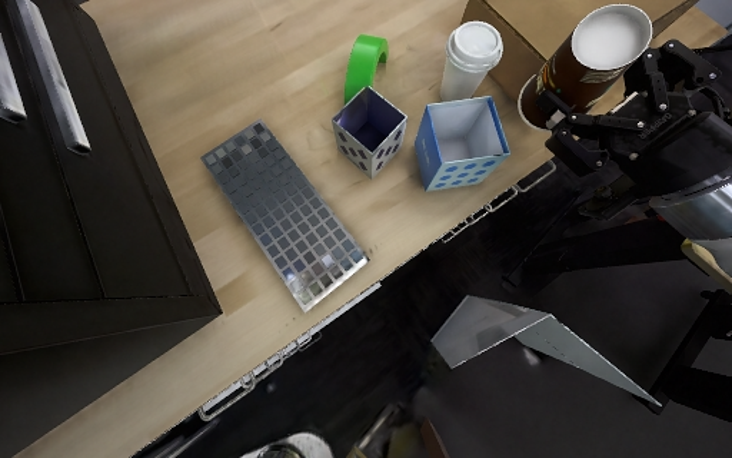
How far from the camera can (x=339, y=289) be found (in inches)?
14.37

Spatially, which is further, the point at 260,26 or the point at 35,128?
the point at 260,26

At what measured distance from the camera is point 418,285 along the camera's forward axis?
1217 millimetres

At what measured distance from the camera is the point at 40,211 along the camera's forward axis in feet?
0.665

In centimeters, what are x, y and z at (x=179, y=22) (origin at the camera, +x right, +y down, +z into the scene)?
(-37.5, -41.5, 49.1)

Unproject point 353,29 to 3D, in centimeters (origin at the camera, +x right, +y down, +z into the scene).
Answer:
(-2.4, -39.4, 48.3)

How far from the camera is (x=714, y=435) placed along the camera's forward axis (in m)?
1.058

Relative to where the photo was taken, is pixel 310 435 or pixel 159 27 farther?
pixel 310 435

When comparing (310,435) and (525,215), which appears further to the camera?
(525,215)

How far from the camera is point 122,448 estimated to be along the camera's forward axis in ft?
1.048

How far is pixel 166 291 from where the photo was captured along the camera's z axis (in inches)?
11.05

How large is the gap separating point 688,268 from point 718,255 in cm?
160.4

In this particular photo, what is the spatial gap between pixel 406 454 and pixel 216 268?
1.203m

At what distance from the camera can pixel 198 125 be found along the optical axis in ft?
1.423

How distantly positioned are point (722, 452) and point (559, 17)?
6.214 ft

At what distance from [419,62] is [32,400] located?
2.169 feet

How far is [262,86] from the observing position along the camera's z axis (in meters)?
0.452
